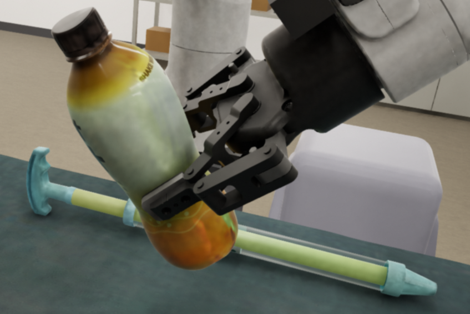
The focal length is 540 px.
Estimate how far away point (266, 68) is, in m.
0.368
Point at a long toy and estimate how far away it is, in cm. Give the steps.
Location: (369, 277)
Endpoints: (331, 277), (338, 249)
Size in the image = √((338 − 331)² + (277 − 249)²) = 29 px
True size ≈ 2.8 cm
Depth = focal length × true size / size in the image = 540 × 2.8 / 29 = 52.1 cm
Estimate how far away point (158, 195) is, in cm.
35.6
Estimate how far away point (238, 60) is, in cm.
40.3
